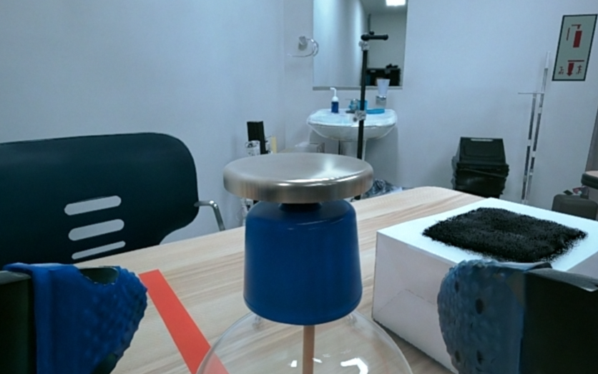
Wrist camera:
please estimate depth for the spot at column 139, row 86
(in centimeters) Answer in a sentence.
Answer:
Along the camera's viewing axis, the spot at column 139, row 86 is 126.7 cm out.
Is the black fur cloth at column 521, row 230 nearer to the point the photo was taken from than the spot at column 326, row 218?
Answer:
No
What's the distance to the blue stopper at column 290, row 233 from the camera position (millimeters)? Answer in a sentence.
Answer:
The depth of the blue stopper at column 290, row 233 is 107 mm.
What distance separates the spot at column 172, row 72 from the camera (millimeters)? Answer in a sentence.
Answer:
The depth of the spot at column 172, row 72 is 1430 mm.
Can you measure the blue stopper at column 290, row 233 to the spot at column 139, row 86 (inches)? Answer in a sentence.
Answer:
The blue stopper at column 290, row 233 and the spot at column 139, row 86 sit about 51.9 in from each other.
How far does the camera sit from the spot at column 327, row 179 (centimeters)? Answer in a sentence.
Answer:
The spot at column 327, row 179 is at a depth of 10.0 cm.
